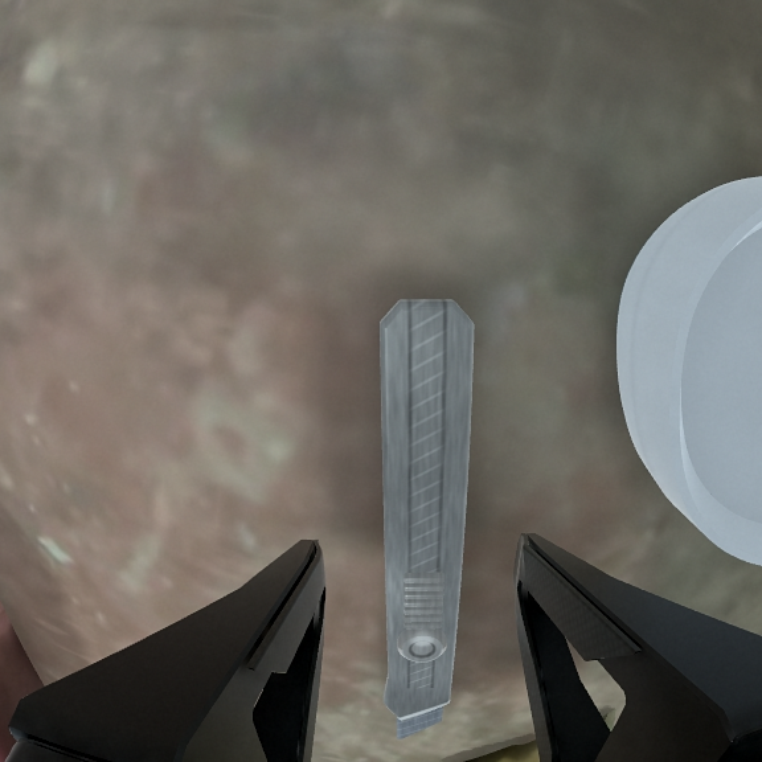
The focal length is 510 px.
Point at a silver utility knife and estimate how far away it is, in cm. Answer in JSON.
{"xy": [433, 512], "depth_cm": 12.4}
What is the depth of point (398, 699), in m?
0.15
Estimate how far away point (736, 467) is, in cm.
9.9
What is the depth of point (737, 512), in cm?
10.3
